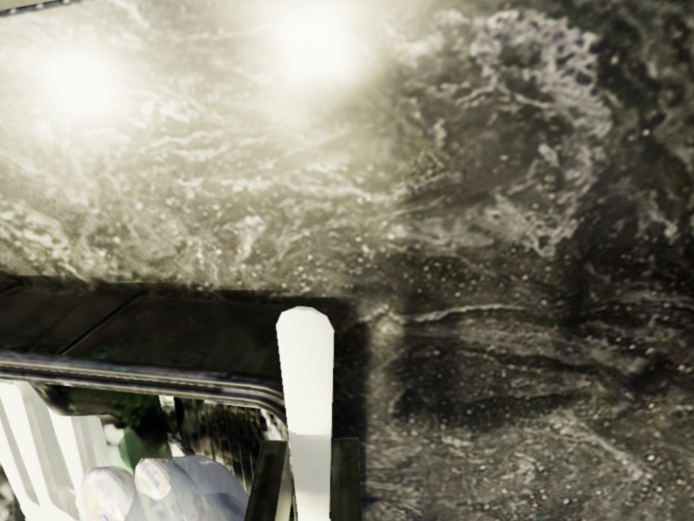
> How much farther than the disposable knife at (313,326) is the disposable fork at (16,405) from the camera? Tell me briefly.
The disposable fork at (16,405) sits 12.8 centimeters further back.
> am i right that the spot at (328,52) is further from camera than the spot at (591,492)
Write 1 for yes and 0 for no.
0
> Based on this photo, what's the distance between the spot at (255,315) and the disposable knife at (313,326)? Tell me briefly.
Around 14.4 centimeters, point to point.
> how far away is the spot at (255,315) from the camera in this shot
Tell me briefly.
23.1 centimeters or so.
